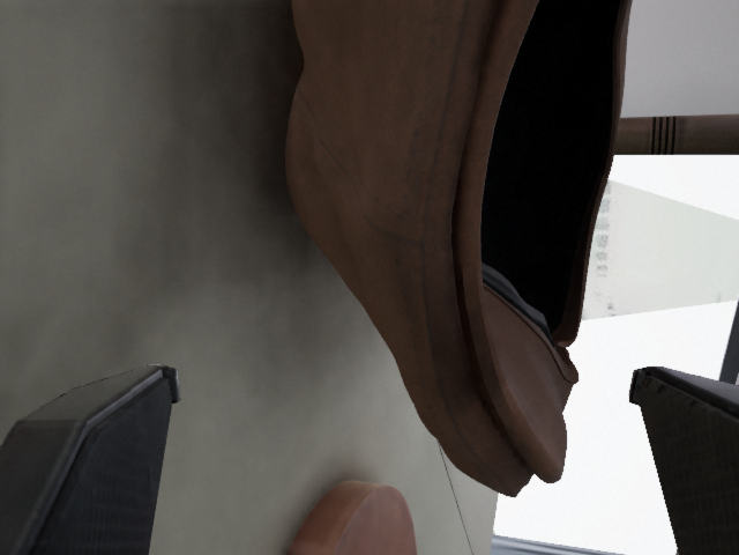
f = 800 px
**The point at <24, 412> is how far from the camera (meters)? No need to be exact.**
0.12m

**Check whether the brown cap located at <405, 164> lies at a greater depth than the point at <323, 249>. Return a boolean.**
false

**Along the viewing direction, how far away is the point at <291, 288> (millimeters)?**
217mm

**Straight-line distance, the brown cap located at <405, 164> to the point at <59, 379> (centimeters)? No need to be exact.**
7cm

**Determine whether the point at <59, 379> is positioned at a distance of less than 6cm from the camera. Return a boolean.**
false

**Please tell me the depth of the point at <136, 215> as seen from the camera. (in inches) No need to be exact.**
6in

